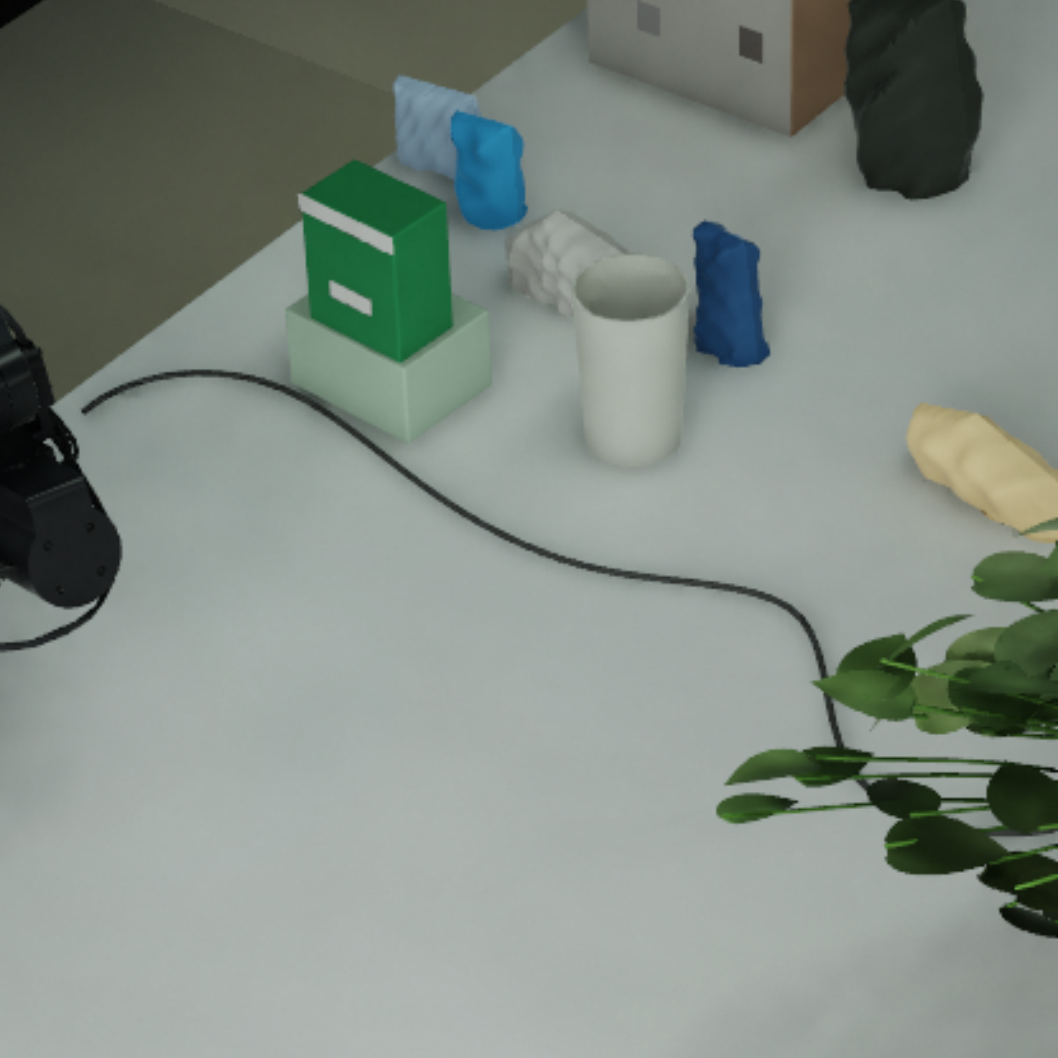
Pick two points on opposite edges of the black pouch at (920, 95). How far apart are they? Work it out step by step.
Actual span ≈ 9.2 cm
Edge pixels: (843, 95), (984, 95)
Span in pixels = 984 − 843 = 141 px
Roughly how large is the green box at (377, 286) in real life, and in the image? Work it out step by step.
Actual span ≈ 11.7 cm
Edge pixels: (370, 165), (381, 354)
Span in pixels = √((381 − 370)² + (354 − 165)²) = 189 px
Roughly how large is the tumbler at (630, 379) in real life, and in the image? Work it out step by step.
Actual span ≈ 13.2 cm
Edge pixels: (630, 253), (630, 466)
Span in pixels = 466 − 253 = 213 px
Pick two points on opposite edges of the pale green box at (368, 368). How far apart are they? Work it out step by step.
Actual span ≈ 12.8 cm
Edge pixels: (291, 368), (491, 368)
Span in pixels = 491 − 291 = 200 px
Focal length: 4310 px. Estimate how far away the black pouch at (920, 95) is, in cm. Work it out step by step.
Distance from the camera = focal length × actual span / span in pixels = 4310 × 9.2 / 141 = 281.2 cm
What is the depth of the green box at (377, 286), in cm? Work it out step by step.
Distance from the camera = focal length × actual span / span in pixels = 4310 × 11.7 / 189 = 266.8 cm
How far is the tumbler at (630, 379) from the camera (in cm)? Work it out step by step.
Distance from the camera = focal length × actual span / span in pixels = 4310 × 13.2 / 213 = 267.1 cm
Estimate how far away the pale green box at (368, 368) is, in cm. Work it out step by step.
Distance from the camera = focal length × actual span / span in pixels = 4310 × 12.8 / 200 = 275.8 cm
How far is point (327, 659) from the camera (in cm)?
255.2
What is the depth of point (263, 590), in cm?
260.6
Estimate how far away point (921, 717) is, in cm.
218.8
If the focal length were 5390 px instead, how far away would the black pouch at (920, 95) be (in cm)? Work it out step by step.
Distance from the camera = focal length × actual span / span in pixels = 5390 × 9.2 / 141 = 351.7 cm
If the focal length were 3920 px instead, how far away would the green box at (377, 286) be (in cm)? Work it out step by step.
Distance from the camera = focal length × actual span / span in pixels = 3920 × 11.7 / 189 = 242.7 cm
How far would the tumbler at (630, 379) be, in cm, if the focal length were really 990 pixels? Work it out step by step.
Distance from the camera = focal length × actual span / span in pixels = 990 × 13.2 / 213 = 61.4 cm
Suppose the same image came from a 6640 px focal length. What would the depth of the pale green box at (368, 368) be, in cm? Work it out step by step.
Distance from the camera = focal length × actual span / span in pixels = 6640 × 12.8 / 200 = 425.0 cm
